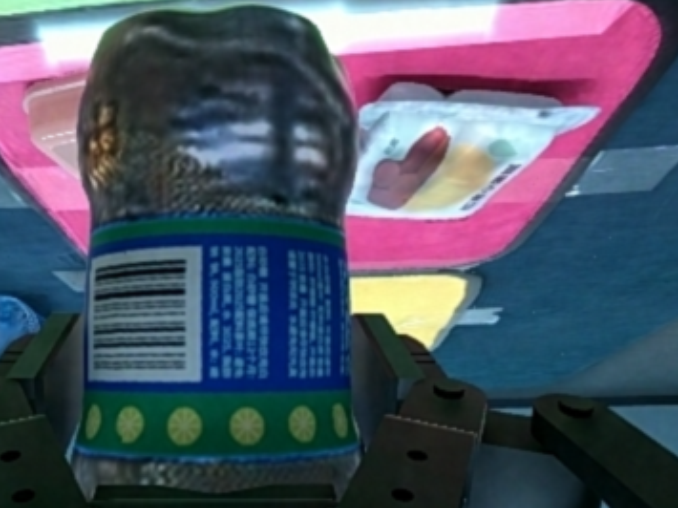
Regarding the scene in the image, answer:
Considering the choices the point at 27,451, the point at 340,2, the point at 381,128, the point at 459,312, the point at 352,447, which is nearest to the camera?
the point at 27,451

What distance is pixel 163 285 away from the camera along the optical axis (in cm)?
11.8

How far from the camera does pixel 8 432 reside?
0.083 meters

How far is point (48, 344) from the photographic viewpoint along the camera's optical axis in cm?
12.6

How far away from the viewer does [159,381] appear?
4.58 inches

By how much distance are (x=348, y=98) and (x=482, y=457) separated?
0.073 meters

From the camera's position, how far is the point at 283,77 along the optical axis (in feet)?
0.414

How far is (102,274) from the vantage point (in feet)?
0.412

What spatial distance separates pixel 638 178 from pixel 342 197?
0.307 m

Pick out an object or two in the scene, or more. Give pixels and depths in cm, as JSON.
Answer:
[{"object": "white snack packet", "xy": [466, 130], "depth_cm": 29.7}]

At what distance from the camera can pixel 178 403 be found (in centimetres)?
11.5

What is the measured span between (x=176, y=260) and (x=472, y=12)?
0.583 feet

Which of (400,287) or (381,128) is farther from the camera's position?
(400,287)

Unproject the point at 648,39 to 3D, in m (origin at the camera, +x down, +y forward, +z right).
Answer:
(-0.081, 0.280, 0.115)

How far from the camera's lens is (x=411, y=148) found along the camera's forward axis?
297 millimetres

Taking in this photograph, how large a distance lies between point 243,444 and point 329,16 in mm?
178

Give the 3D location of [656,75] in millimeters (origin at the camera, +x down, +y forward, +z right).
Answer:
(-73, 303, 127)

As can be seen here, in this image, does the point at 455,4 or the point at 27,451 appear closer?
the point at 27,451
